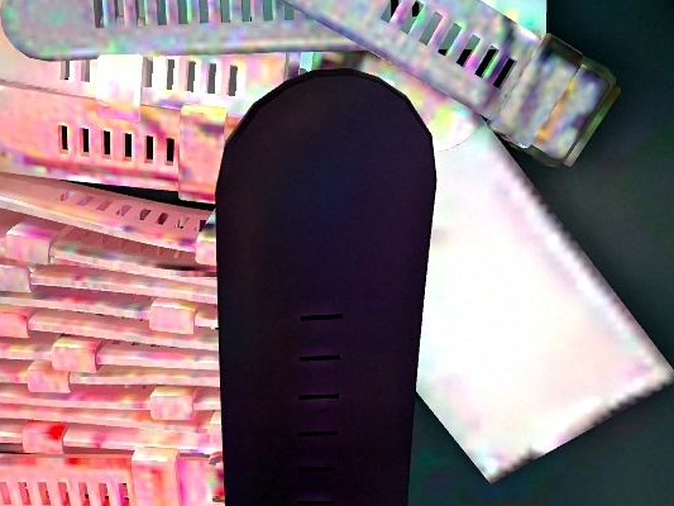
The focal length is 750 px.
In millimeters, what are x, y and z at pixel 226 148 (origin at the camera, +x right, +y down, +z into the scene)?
(-9, -9, 64)

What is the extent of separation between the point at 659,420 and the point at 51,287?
6.21 inches

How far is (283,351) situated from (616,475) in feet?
0.520

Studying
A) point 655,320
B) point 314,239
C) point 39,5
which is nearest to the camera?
point 314,239

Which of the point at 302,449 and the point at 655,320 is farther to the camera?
the point at 655,320

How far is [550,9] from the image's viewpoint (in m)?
0.175

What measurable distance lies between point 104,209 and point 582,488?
14.4 cm

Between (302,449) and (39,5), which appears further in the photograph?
(39,5)

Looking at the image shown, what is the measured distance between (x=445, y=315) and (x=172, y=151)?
0.080 meters

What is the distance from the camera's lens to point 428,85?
0.174 metres

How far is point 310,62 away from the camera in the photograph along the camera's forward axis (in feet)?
0.573

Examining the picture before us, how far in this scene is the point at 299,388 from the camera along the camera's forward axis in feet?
0.251

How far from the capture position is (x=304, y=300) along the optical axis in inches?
2.82

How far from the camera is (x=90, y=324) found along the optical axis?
0.176 m

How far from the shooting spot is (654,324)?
19.2 cm

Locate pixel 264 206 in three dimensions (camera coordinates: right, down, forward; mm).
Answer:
(-6, -4, 67)

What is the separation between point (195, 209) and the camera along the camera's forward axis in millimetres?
187
